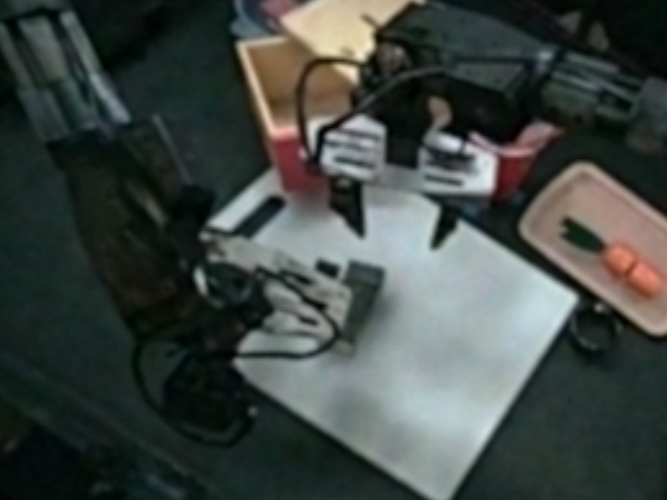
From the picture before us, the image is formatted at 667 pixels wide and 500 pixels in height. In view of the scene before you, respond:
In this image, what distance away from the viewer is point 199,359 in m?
0.53

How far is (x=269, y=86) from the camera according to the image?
0.82m

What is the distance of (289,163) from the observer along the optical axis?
2.422ft

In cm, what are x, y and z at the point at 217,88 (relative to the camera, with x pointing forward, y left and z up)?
(87.2, 10.0, 17.8)

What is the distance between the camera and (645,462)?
603 mm

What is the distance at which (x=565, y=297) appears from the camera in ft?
2.29

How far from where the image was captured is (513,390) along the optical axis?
0.65m

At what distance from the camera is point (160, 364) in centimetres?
70.0

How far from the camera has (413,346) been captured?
2.235 ft

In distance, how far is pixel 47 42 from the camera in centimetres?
47.1

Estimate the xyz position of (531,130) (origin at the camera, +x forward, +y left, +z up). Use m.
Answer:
(0.726, -0.232, 0.136)
